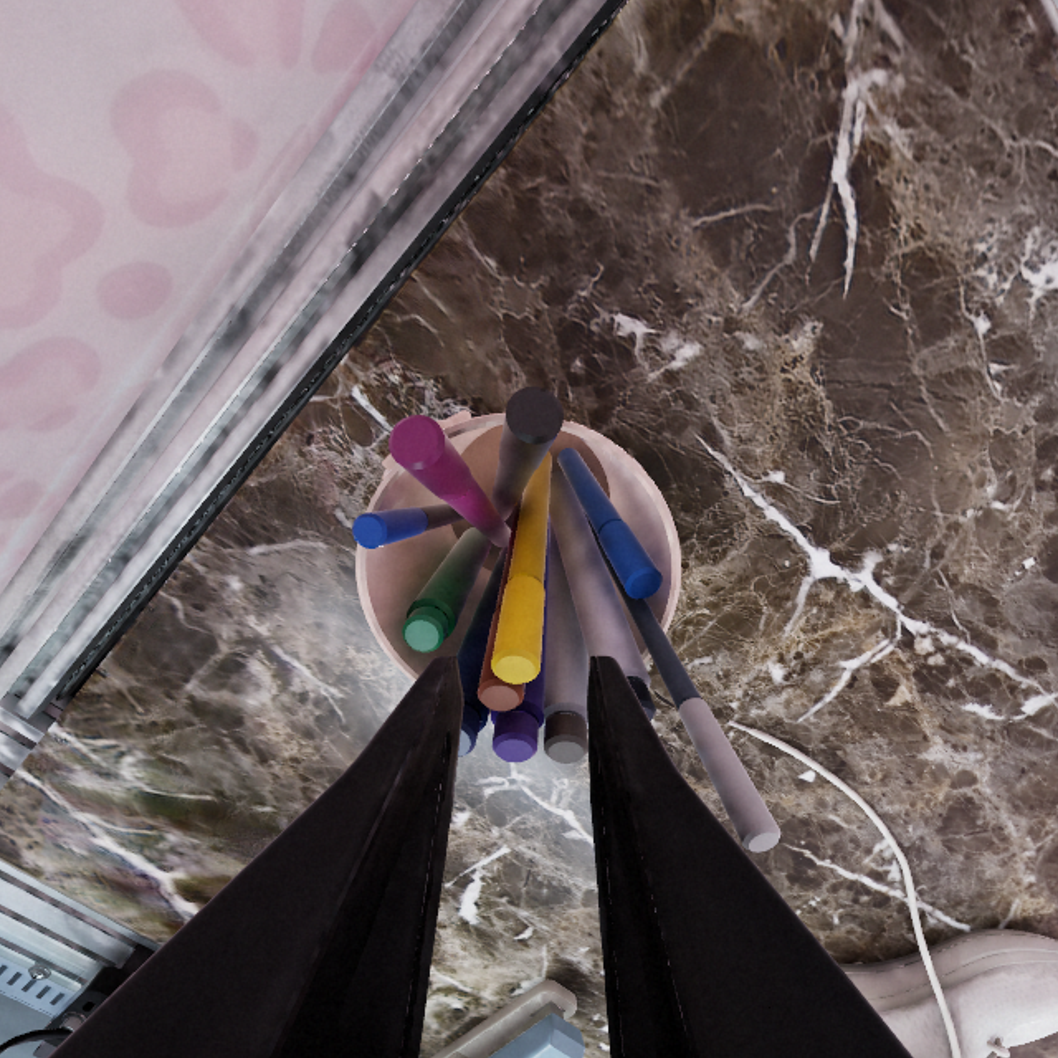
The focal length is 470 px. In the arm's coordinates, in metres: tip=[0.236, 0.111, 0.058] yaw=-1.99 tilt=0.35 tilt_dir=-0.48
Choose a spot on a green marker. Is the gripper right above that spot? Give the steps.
Green marker: at (445, 589)
Where the gripper would land: (526, 660)
Gap right in the image ≈ -0.028 m
Gap up in the image ≈ -0.001 m
Image right, in the arm's axes = (cos(yaw), sin(yaw)) = (cos(-1.99), sin(-1.99)) = (-0.407, -0.913)
Image up, in the arm's axes = (-sin(yaw), cos(yaw)) = (0.913, -0.407)
Move = gap right · image right + gap up · image up = -0.028 · (-0.407, -0.913) + (-0.001) · (0.913, -0.407) = (0.010, 0.026) m
Goal = tip + move = (0.236, 0.111) + (0.010, 0.026) = (0.246, 0.137) m
Distance to move = √(0.010² + 0.026²) = 0.028 m
Lined up (within 0.02 m)? 0.028 ≥ 0.02, so no
